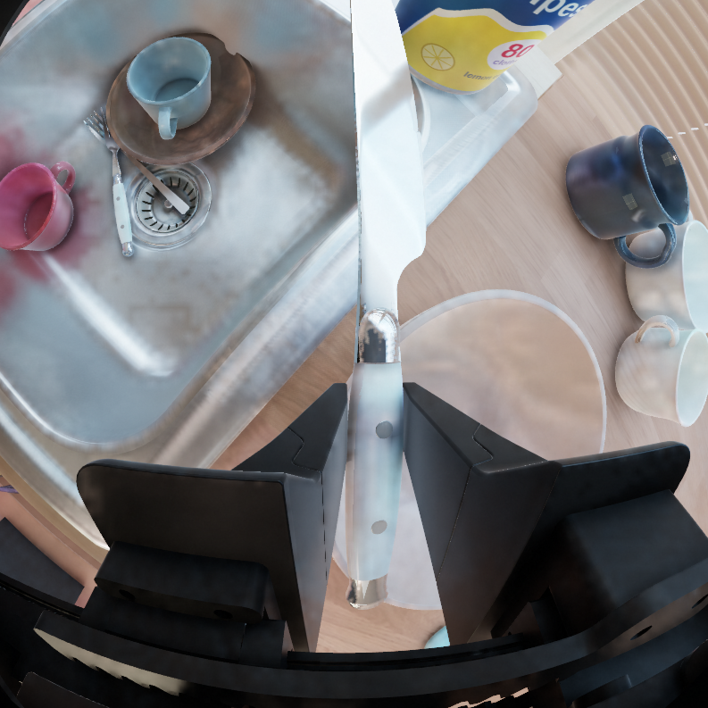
Relative to the camera, the surface at x=288, y=428 sits at a depth of 8 centimetres.
The red cup located at x=31, y=192 is at a depth of 30 centimetres.
In this image, the depth of the grey blue mug located at x=170, y=68 is roughly 31 centimetres.
